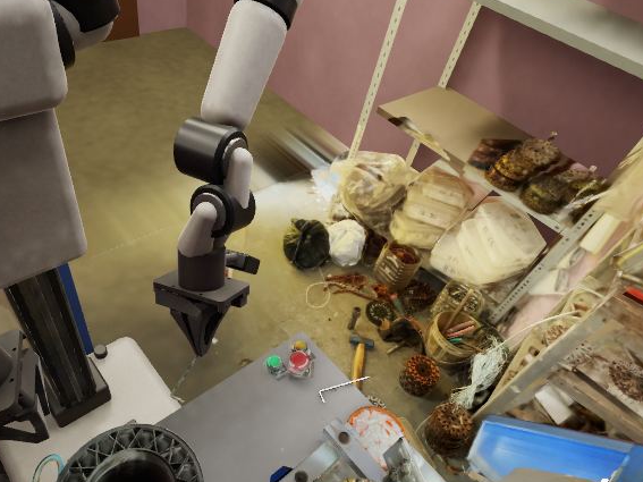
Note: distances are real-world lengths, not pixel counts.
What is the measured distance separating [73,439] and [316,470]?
881 millimetres

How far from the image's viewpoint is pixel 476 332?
1876mm

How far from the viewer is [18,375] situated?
0.392 metres

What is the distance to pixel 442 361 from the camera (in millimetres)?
1850

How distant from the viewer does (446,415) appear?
1.581m

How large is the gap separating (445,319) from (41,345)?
4.853 ft

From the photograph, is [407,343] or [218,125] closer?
[218,125]

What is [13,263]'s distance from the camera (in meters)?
0.625

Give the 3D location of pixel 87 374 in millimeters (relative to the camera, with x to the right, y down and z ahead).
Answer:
(-612, 350, 1113)

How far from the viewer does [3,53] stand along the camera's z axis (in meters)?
0.443

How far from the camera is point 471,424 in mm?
1587

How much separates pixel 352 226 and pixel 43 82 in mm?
1703

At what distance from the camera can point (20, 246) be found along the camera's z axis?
2.028 ft

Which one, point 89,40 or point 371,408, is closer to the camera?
point 89,40

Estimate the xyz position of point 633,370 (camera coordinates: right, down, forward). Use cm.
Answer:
(85.7, 36.2, 132.2)

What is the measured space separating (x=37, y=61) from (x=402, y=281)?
5.804ft

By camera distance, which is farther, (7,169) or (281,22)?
(7,169)

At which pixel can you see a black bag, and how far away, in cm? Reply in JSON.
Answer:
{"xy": [305, 252], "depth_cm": 206.3}
